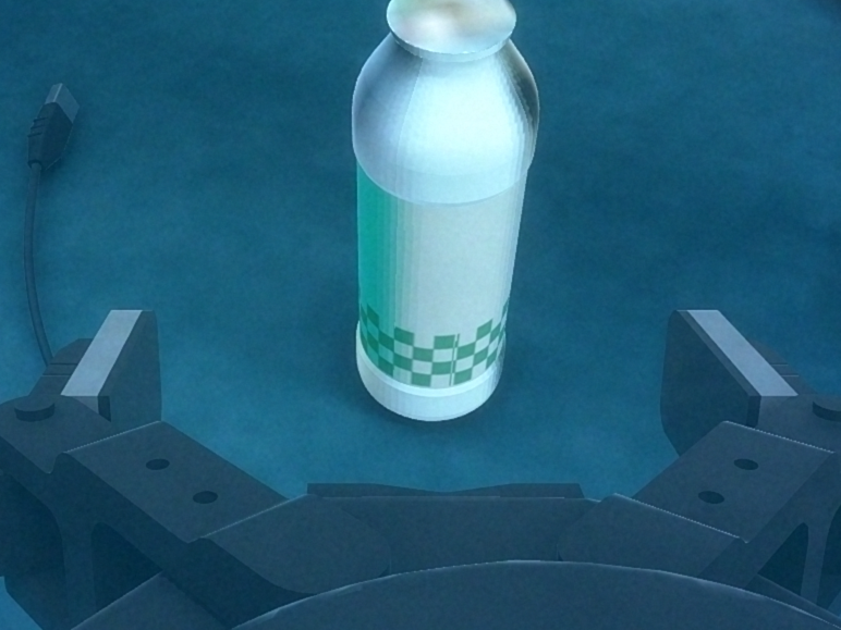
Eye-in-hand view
**In this wrist-cam shot, is the usb cable seen at (53, 130) on the left or the right side of the fingers?**
Left.

**Can you confirm the point at (662, 338) lies to the right of the end effector?**
Yes.

**Say whether the arm needs to shift left or right to align with the point at (701, 72).**
Right.

**How much do I need to move up or down, in my own frame, to center the gripper on the usb cable seen at (53, 130) in millimetres? Spell it out.**
Up by eight millimetres.

**does the gripper's pointing line pass within 15 millimetres of the point at (406, 114)**
No.

